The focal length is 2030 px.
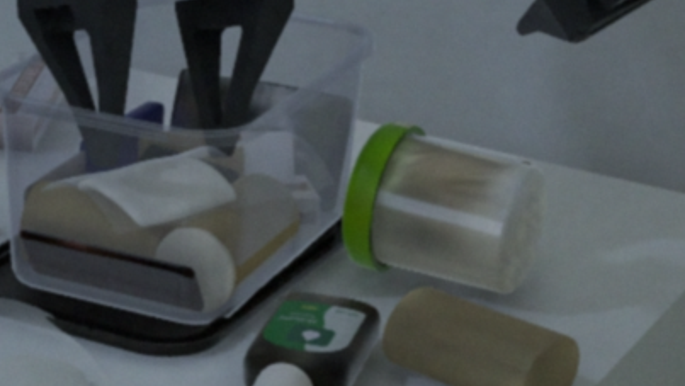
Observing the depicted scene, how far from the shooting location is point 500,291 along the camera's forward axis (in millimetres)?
925

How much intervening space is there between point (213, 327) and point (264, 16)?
0.140 meters

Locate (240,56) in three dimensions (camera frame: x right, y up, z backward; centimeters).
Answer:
(-4.6, 6.1, -90.7)

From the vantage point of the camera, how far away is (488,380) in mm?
818

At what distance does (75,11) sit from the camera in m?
0.850

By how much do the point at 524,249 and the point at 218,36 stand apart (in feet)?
0.565

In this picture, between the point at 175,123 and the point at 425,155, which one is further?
the point at 175,123

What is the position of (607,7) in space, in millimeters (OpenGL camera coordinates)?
(82, 57, -629)

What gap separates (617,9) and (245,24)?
0.947ft

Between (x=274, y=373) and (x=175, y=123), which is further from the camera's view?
(x=175, y=123)

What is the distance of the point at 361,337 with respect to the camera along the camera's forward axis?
83.9 cm

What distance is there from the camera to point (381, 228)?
925mm

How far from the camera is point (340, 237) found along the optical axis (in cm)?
98.8

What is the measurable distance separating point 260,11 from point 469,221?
13.2 cm

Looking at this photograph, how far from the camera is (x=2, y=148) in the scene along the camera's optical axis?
1.075 m

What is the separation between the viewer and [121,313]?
885mm

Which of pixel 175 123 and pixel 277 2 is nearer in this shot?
pixel 277 2

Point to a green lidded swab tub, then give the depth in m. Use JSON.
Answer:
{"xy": [495, 230], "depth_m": 0.903}

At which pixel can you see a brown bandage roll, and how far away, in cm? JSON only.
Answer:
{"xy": [507, 369], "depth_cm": 81.3}
